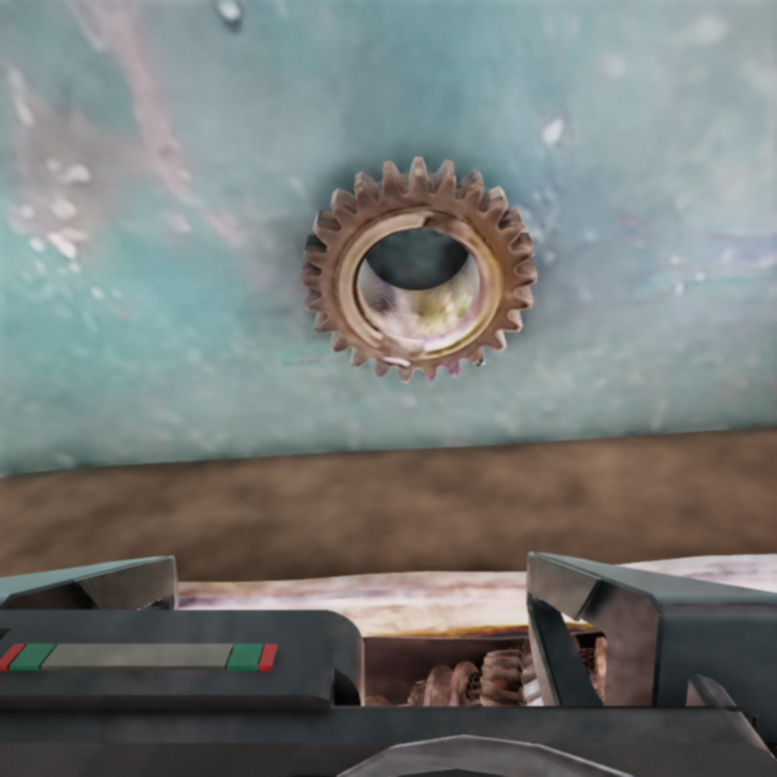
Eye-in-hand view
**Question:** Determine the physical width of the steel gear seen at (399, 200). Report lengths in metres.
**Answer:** I'd say 0.076 metres.

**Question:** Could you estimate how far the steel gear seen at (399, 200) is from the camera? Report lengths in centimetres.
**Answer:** Somewhere near 22.7 centimetres.

